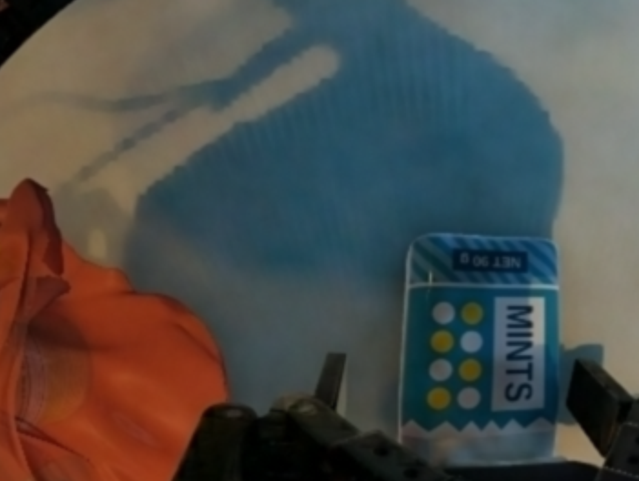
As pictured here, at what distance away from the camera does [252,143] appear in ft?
0.727

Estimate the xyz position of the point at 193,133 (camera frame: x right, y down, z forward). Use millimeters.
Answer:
(-68, -57, 229)

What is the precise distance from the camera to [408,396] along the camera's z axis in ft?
0.483

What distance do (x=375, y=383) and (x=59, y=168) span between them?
0.717ft

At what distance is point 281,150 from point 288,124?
15 mm

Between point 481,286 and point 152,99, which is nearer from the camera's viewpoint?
point 481,286

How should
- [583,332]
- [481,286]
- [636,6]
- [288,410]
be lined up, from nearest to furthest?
[288,410] < [481,286] < [583,332] < [636,6]

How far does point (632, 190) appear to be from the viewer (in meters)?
0.187

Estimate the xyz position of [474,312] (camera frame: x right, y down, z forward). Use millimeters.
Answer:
(54, 25, 148)

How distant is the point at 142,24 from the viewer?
259mm

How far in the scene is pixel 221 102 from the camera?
23.1 cm

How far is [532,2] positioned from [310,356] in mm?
239

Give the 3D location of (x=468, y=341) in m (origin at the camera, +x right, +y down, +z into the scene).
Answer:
(0.051, 0.035, 0.146)

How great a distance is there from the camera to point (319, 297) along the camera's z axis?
7.76 inches

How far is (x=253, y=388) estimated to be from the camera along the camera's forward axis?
0.628ft

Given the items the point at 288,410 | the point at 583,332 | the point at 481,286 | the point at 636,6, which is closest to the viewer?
the point at 288,410

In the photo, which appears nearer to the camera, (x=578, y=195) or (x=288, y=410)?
(x=288, y=410)

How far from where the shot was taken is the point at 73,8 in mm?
279

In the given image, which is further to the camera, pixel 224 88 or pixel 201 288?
pixel 224 88

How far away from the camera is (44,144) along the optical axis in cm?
24.6

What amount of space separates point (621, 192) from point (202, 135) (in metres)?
0.220

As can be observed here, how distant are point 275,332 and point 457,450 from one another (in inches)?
3.73

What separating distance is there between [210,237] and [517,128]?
0.162m
